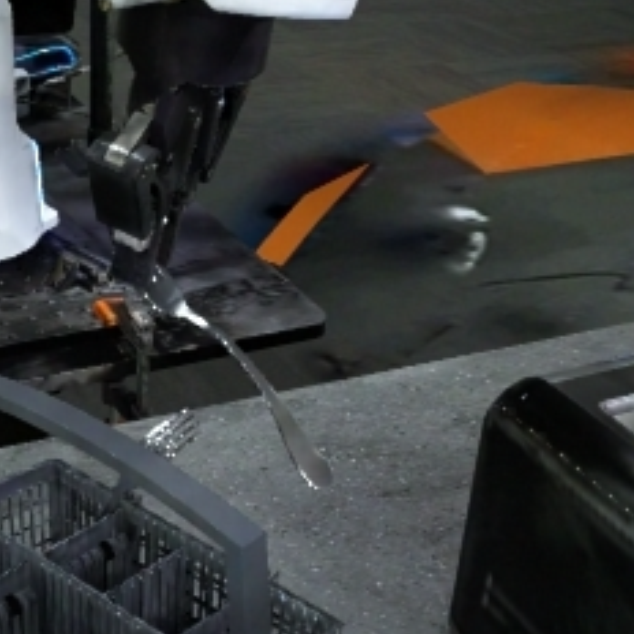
Operator: What's nearer the camera in this picture, pixel [266, 526] or the utensil at [310, 457]?
Robot: utensil at [310, 457]
Operator: Are the camera and pixel [239, 77] separated by more than 100 cm?
Robot: no
Operator: Could you work out the distance between pixel [239, 77] and the utensil at [310, 457] in cm? Leave out the unit.
Robot: 21.5
Operator: At what distance from the camera does pixel [36, 271] appear in cm? Leave out the unit.
Robot: 122.7
